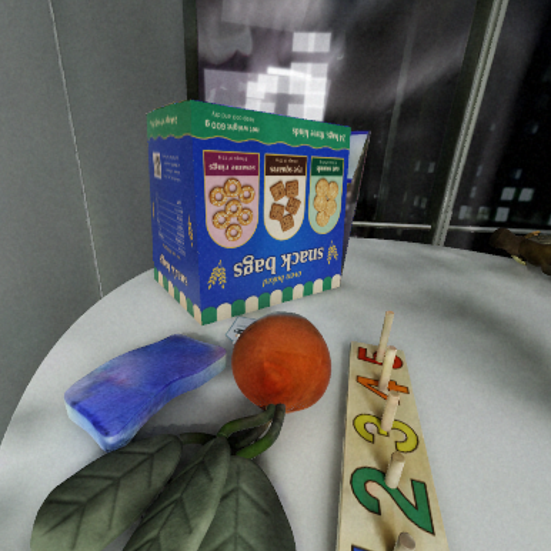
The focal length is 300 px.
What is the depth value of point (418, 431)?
around 0.21 m
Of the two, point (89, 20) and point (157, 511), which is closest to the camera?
point (157, 511)
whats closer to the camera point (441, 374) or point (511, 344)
point (441, 374)
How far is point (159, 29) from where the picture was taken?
around 1.12 m
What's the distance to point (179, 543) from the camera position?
around 0.13 m
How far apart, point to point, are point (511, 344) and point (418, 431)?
around 0.22 m
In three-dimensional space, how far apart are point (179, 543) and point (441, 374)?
around 0.26 m
